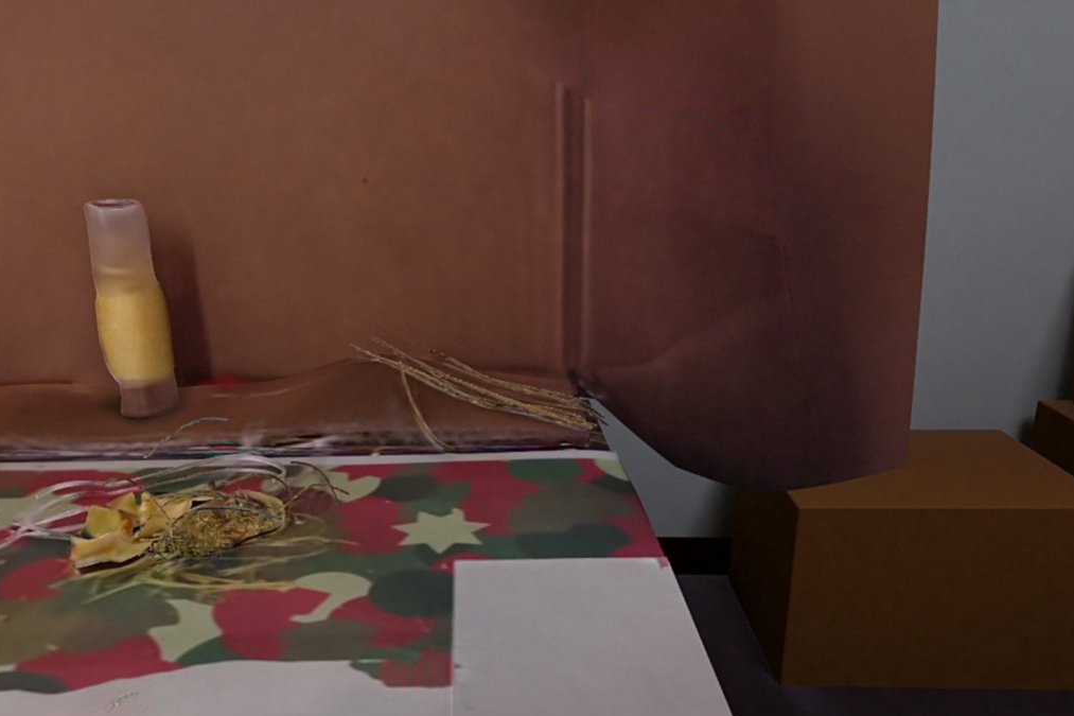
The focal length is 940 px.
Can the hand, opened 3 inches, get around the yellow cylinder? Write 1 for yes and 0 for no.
1
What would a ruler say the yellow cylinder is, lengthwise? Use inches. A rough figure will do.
5
